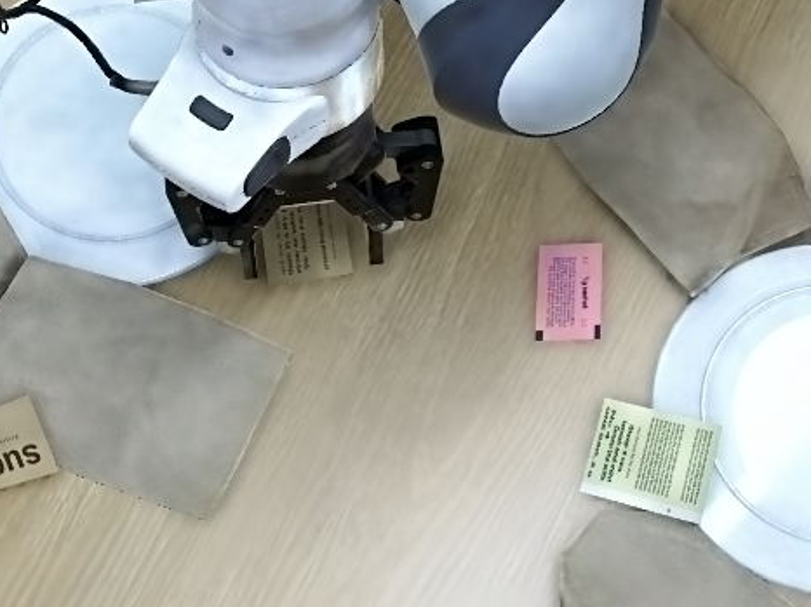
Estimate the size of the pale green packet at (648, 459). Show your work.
True size ≈ 6.3 cm
Endpoints: (591, 445), (711, 475)
Size in the image = √((711 - 591)² + (475 - 445)²) = 124 px
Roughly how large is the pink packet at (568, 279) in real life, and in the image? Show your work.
True size ≈ 5.4 cm
Endpoints: (567, 340), (570, 243)
Size in the image = √((570 - 567)² + (340 - 243)²) = 97 px
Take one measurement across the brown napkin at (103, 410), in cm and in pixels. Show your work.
True size ≈ 10.8 cm
Endpoints: (74, 474), (158, 293)
Size in the image = √((158 - 74)² + (474 - 293)²) = 200 px
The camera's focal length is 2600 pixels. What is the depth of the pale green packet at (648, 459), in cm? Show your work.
Distance = focal length × true size / size in the image = 2600 × 6.3 / 124 = 132.1 cm
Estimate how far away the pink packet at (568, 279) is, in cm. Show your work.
Distance = focal length × true size / size in the image = 2600 × 5.4 / 97 = 144.7 cm
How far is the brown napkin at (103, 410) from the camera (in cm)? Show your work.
Distance = focal length × true size / size in the image = 2600 × 10.8 / 200 = 140.4 cm
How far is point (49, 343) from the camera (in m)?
1.402
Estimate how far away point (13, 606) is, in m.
1.357
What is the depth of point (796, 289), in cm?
137.3
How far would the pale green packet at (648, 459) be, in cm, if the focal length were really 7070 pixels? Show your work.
Distance = focal length × true size / size in the image = 7070 × 6.3 / 124 = 359.2 cm
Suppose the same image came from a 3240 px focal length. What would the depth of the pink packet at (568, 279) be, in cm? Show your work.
Distance = focal length × true size / size in the image = 3240 × 5.4 / 97 = 180.4 cm
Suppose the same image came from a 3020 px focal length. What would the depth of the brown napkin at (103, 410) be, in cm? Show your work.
Distance = focal length × true size / size in the image = 3020 × 10.8 / 200 = 163.1 cm
